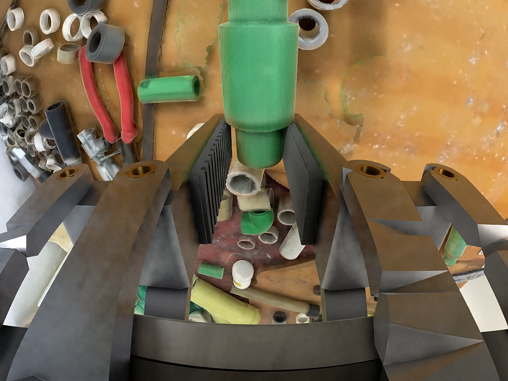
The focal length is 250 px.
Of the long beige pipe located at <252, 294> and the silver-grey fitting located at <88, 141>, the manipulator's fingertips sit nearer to the silver-grey fitting.
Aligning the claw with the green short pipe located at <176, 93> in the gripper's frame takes 6.2 cm left and 1.2 cm up.
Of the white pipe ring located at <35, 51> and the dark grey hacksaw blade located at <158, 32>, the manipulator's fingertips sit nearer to the dark grey hacksaw blade.
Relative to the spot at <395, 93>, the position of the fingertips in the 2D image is lower.
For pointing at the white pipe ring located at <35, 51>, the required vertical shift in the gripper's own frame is up.
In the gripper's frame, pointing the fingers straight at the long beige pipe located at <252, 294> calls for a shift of 0.7 cm left and 32.6 cm down.
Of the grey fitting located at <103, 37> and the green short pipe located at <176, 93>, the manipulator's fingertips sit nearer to the green short pipe.
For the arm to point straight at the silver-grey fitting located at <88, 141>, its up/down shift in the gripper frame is 3.2 cm down.
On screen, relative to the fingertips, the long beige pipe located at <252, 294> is lower.
